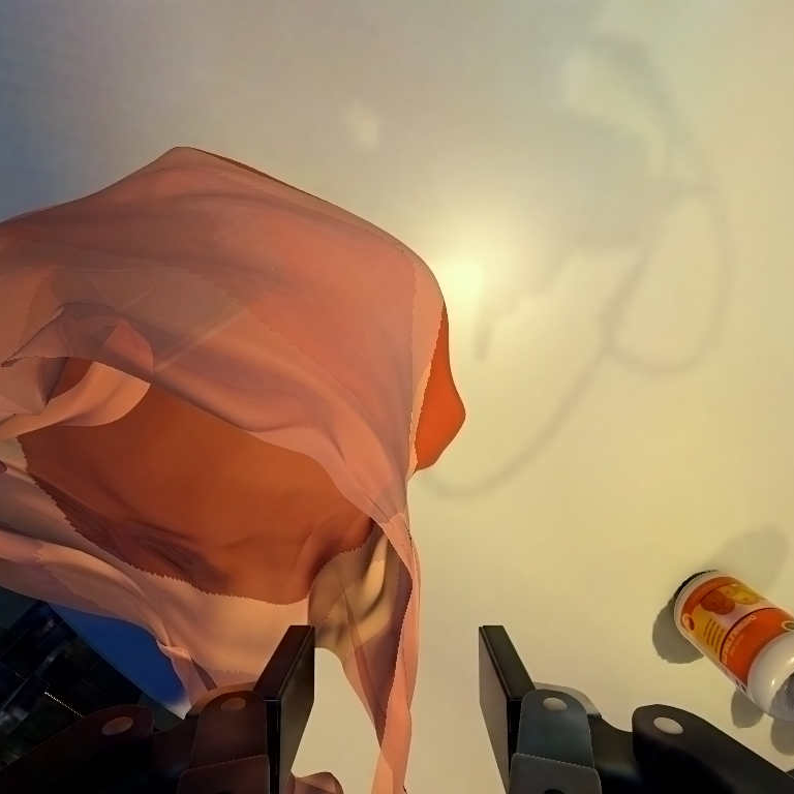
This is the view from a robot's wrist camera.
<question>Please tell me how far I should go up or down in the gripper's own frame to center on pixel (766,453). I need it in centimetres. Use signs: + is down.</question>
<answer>-5.4</answer>
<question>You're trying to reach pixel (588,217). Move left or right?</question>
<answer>right</answer>
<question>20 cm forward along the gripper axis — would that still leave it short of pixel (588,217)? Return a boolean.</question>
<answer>False</answer>
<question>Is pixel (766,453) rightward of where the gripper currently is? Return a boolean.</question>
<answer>True</answer>
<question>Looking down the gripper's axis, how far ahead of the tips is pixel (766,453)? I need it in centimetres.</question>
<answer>17.8</answer>
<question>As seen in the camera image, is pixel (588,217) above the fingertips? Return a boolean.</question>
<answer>True</answer>
